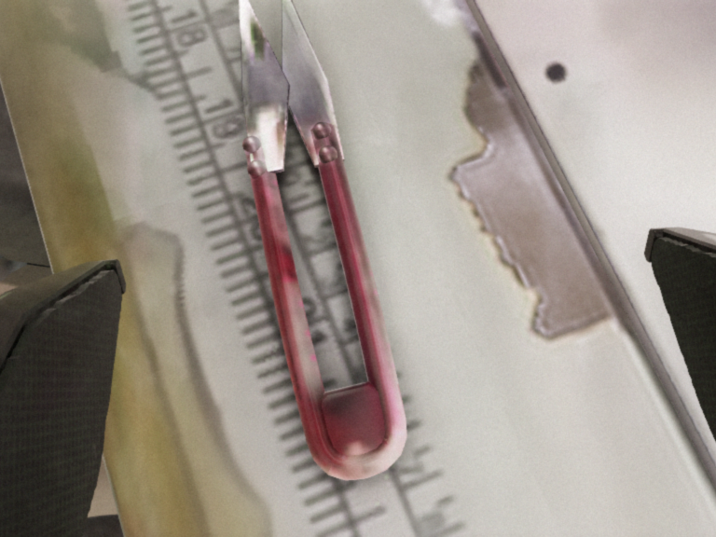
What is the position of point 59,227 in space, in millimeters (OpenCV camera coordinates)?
(-63, -9, 151)

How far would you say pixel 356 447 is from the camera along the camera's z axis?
12.6cm

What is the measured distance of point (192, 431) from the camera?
5.32 inches

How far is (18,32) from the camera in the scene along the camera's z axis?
0.541 feet

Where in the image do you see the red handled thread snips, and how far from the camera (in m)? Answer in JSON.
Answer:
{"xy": [378, 433], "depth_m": 0.127}

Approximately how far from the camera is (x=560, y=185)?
15.1cm

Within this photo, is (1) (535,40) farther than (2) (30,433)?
Yes

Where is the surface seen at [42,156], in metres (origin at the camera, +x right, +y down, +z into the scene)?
(-0.069, -0.025, 0.156)

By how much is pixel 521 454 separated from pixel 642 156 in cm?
7.1

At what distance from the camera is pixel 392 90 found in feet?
0.52

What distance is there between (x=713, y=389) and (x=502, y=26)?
0.10 meters

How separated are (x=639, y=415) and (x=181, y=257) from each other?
0.319 feet

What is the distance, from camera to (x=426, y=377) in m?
0.14

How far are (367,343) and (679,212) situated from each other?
0.07 m

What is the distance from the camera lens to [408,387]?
0.14 m

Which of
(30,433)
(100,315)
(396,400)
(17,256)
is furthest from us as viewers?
(17,256)

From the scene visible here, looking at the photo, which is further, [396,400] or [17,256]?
[17,256]

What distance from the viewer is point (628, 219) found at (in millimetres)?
148
